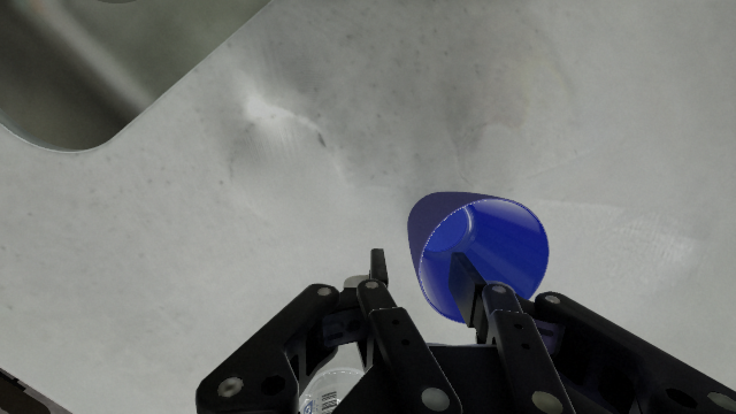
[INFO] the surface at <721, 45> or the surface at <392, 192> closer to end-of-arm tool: the surface at <392, 192>
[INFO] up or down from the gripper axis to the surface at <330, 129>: up
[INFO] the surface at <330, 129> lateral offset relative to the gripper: 5.2cm to the left
